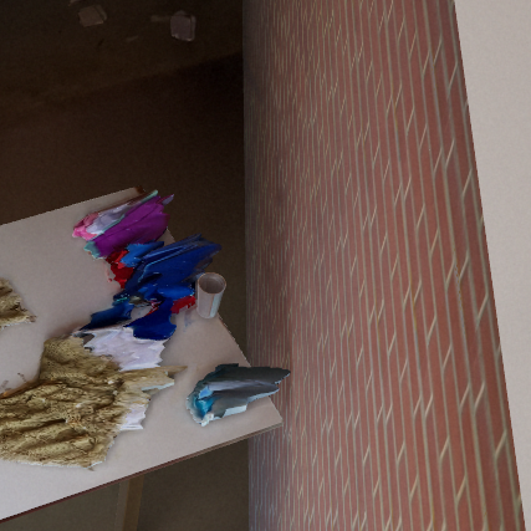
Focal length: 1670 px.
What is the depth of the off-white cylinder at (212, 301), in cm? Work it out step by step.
Actual size ≈ 12.4 cm
Edges: (212, 272), (212, 317)
Size in the image = 317 − 272 = 45 px
Depth = focal length × actual size / size in the image = 1670 × 12.4 / 45 = 460.2 cm
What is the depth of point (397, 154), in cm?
317.0
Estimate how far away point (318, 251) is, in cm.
409.7
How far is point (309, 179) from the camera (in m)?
4.368
